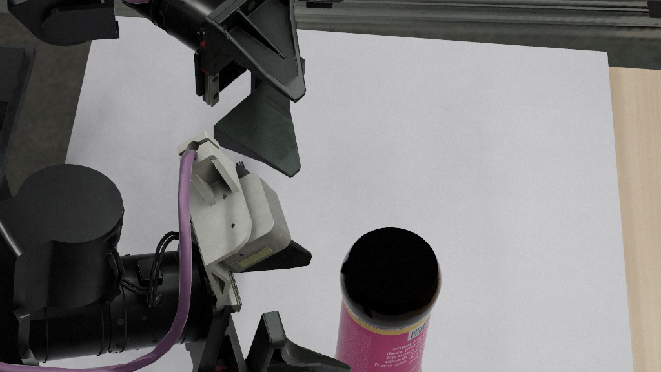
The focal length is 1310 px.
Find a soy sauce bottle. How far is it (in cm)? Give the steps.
Position in the image: (409, 283)
Edges: (342, 297), (434, 304)
Apparent span = √((434 - 342)² + (304 - 297)²) = 92 px
Actual span ≈ 6.0 cm
Depth = focal length × actual span / apparent span = 1310 × 6.0 / 92 = 85.4 cm
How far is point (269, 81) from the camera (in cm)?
92.2
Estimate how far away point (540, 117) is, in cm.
121.6
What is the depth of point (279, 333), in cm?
74.3
